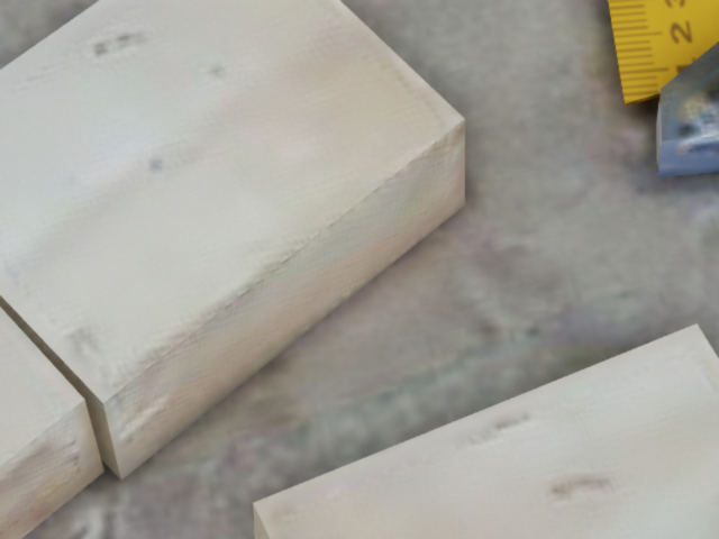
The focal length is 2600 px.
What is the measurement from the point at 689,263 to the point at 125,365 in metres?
0.129

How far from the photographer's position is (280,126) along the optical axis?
0.544 m

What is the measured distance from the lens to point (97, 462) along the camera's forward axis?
0.535m

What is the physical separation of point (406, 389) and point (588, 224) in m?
0.057

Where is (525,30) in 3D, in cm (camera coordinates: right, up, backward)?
(3.8, 5.5, -59.6)

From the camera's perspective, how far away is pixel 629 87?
1.895 ft

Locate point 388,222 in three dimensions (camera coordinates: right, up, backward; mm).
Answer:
(6, 10, -550)

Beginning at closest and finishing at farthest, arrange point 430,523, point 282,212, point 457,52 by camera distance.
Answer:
1. point 430,523
2. point 282,212
3. point 457,52

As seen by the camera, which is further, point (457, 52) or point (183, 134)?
point (457, 52)

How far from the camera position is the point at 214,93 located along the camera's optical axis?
549 mm

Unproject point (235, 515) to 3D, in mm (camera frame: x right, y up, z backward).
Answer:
(-26, -51, -535)

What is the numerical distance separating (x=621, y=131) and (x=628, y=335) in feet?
0.171

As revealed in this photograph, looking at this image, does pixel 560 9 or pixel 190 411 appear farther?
pixel 560 9

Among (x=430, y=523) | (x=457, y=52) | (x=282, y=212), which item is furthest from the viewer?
(x=457, y=52)

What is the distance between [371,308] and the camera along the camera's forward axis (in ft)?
1.834

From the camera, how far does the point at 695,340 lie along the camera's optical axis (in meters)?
0.517

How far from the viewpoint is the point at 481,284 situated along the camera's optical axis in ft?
1.842

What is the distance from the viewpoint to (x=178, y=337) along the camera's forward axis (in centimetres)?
51.9

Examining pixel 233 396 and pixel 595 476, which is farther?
pixel 233 396

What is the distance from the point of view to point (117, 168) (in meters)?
0.540

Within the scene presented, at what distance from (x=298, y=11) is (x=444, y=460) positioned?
0.112m
